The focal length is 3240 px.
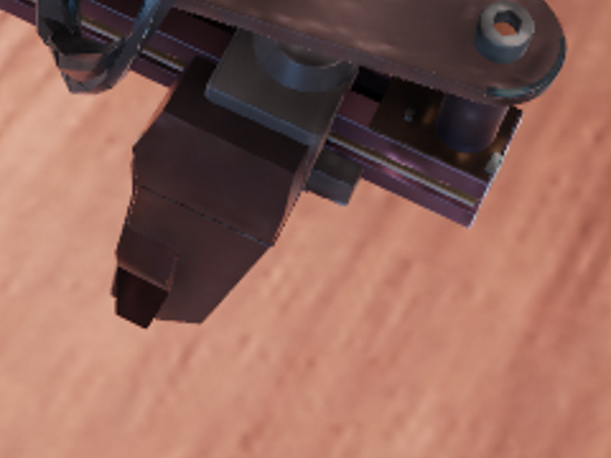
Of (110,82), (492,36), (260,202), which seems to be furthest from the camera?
(260,202)

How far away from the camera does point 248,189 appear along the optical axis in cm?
32.8

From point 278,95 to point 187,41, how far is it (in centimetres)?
1.1

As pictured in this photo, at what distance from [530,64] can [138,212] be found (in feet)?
0.172

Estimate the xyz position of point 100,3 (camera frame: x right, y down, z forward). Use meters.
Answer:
(-0.021, -0.023, 0.326)

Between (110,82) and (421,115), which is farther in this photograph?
(421,115)

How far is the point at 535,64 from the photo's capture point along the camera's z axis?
0.310m

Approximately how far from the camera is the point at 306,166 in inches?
12.91

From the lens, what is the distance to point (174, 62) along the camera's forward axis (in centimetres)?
33.2

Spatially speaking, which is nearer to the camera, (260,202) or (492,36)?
(492,36)

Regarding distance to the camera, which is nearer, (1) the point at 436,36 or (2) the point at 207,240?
(1) the point at 436,36

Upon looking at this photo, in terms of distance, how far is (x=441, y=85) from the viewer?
12.18 inches

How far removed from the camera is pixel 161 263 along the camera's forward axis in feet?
1.141

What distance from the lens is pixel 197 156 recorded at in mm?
327

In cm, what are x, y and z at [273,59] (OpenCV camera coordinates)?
(-0.3, -1.7, 32.3)

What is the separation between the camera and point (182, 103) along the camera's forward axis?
0.324 meters

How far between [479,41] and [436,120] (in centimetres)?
1.8

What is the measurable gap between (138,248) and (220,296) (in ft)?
0.035

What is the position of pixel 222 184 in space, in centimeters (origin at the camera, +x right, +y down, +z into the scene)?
(-0.8, -0.5, 32.9)

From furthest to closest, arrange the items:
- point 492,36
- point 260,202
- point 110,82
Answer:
point 260,202, point 492,36, point 110,82

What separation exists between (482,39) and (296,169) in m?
0.026

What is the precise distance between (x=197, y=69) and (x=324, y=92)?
0.013 metres

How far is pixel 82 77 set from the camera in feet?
0.906
